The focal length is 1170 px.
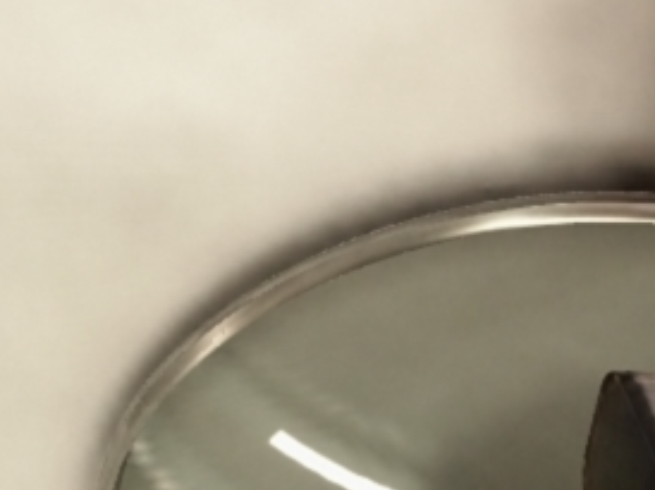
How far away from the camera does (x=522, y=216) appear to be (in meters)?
0.269

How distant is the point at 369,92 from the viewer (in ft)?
0.853

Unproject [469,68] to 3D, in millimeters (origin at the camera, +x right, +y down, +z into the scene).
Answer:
(31, -39, 258)

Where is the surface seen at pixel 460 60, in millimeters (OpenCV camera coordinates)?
(29, -40, 257)

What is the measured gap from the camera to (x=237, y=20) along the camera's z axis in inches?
9.70

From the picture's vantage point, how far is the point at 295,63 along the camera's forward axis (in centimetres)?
25.4

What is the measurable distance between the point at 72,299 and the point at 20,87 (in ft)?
0.205

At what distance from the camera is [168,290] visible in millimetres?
292

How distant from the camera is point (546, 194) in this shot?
27.1cm

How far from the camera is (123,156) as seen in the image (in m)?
0.266

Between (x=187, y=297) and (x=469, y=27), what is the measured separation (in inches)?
3.85

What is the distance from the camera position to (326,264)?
0.275 metres

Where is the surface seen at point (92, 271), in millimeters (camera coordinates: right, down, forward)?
(-58, 7, 286)

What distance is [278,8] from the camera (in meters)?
0.245
